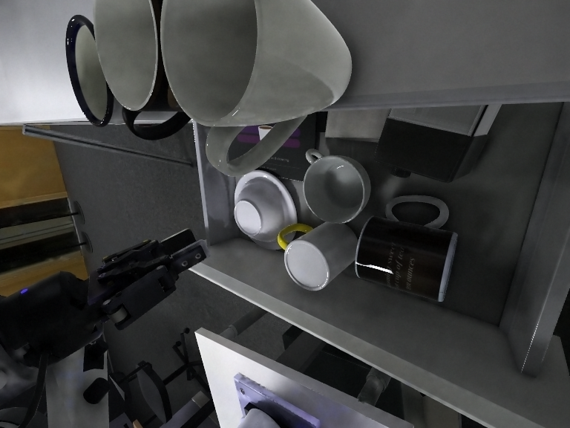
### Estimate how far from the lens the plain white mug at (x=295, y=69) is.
11.9 centimeters.

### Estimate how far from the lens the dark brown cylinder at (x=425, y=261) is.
29.7 centimeters.

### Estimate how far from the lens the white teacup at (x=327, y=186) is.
43.2 centimeters.

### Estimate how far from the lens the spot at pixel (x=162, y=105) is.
19.2 centimeters.

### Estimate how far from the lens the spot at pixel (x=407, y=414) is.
71.2 centimeters.

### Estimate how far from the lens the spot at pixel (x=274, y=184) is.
49.7 centimeters.

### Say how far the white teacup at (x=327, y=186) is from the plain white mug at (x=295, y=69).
32.0 centimeters.

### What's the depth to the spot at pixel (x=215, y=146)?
15.2 centimeters.

